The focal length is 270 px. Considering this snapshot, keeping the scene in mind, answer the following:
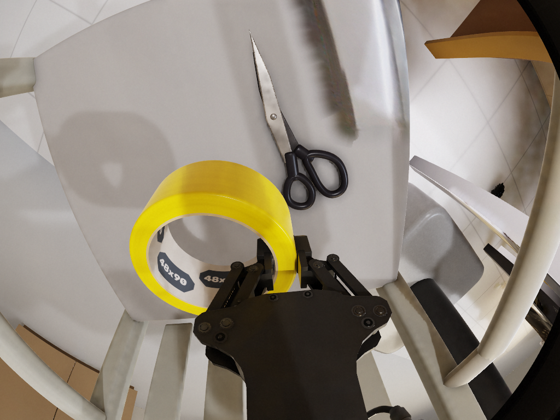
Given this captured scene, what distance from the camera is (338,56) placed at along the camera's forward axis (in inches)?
9.31

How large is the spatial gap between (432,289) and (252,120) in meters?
0.711

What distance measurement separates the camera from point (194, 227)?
311 mm

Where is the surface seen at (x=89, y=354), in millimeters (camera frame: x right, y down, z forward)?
(-1159, 879, 1179)

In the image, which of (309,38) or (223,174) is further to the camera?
(309,38)

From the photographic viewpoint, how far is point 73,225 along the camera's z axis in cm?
80.6

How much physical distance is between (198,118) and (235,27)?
101 mm

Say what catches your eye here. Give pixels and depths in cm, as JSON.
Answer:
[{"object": "yellow tape roll", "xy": [159, 262], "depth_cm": 17.0}, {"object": "scissors", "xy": [289, 147], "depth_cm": 27.1}]

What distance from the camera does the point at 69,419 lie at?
0.828m

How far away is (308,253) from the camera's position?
0.155 meters

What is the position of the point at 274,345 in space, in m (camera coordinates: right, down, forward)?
(-0.002, 0.055, 0.100)

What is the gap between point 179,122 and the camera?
0.837 feet

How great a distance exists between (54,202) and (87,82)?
0.833 meters

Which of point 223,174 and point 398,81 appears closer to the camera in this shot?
point 223,174

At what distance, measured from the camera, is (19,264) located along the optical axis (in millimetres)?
861

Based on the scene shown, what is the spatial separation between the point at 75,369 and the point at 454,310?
1940 millimetres

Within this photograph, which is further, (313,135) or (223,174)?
(313,135)

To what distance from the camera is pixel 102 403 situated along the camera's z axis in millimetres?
234
